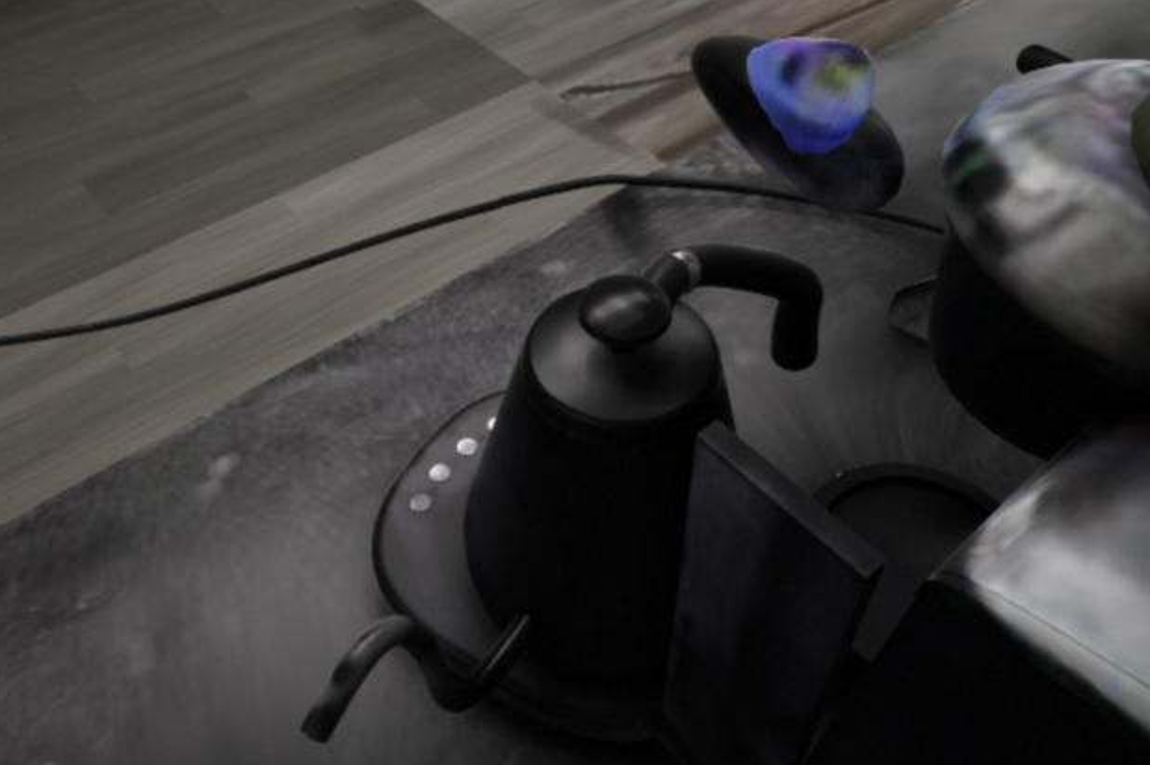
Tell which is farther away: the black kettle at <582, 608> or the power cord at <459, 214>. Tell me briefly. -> The power cord is more distant.
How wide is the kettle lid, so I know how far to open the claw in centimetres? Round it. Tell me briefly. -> It's about 7 centimetres across.
